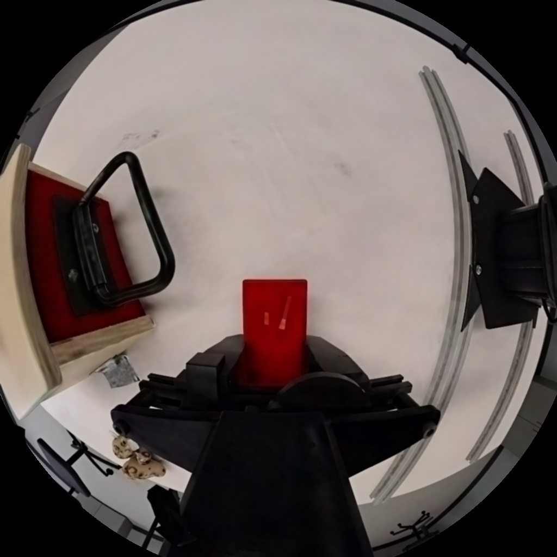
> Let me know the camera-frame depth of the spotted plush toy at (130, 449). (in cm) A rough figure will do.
12 centimeters
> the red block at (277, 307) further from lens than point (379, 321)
no
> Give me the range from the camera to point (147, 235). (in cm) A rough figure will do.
14 centimeters
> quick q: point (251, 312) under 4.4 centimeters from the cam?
no
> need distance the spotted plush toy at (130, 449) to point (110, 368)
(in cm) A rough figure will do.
10 centimeters
